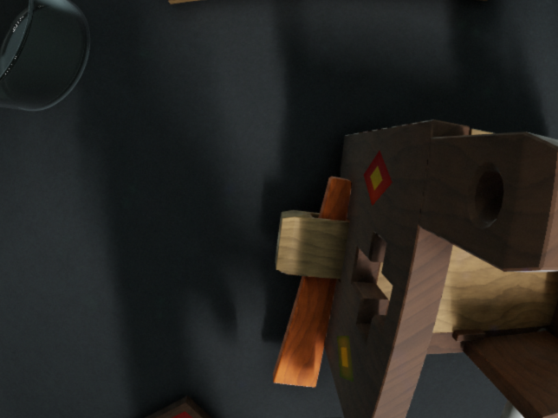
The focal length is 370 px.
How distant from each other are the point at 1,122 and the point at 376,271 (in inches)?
8.18

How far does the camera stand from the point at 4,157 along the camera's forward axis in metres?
0.168

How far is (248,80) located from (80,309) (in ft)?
0.505

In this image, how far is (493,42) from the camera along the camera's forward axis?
0.165 meters

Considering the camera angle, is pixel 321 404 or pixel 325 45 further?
pixel 321 404

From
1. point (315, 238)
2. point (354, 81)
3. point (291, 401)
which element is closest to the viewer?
point (315, 238)

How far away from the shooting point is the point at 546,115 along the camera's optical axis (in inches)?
6.77

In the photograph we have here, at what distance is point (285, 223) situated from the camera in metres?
0.145

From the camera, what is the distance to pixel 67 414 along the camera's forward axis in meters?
0.195

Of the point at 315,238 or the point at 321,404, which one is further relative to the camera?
the point at 321,404

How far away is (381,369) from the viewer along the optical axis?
0.087m

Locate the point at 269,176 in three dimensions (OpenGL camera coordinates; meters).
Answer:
(-0.004, 0.015, -0.173)

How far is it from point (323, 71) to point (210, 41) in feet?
0.184

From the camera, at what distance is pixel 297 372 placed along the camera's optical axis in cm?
16.2

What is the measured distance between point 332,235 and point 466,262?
64mm

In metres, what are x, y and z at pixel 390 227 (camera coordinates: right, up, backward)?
(0.030, -0.005, -0.096)

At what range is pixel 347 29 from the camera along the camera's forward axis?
0.163 meters

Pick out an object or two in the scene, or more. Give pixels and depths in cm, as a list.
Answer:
- end board (446,196): 6.6 cm
- dark glass (20,18): 15.1 cm
- wedge (297,348): 15.9 cm
